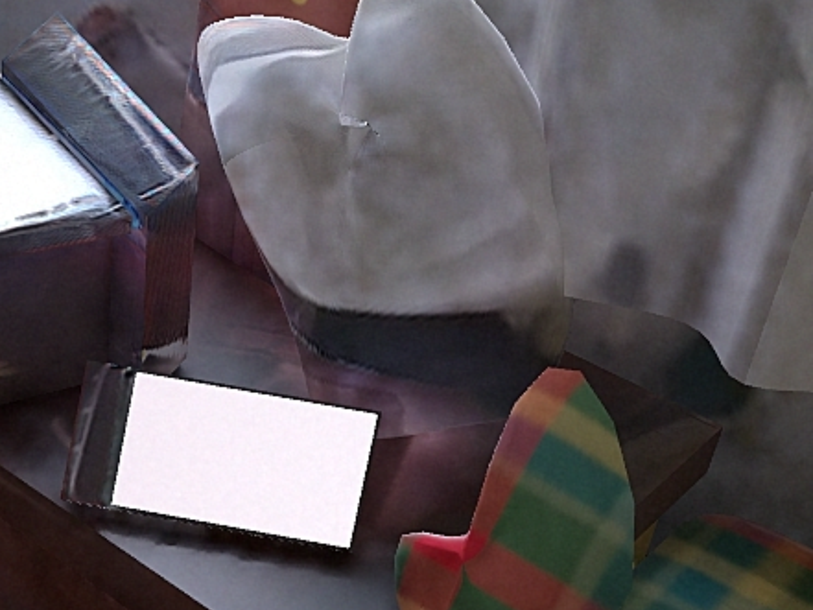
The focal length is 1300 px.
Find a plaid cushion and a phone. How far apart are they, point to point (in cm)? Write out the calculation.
Plaid cushion: pixel (568, 559), depth ≈ 58.8 cm
Phone: pixel (327, 461), depth ≈ 64.8 cm
Gap across the image ≈ 11.7 cm
Depth gap = 64.8 - 58.8 = 6.0 cm
Distance = sqrt(gap across the image^2 + depth gap^2) = sqrt(11.7^2 + 6.0^2) = 13.1 cm
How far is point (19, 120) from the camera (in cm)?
72.0
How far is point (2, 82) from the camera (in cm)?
74.8
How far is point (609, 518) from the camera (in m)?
0.590
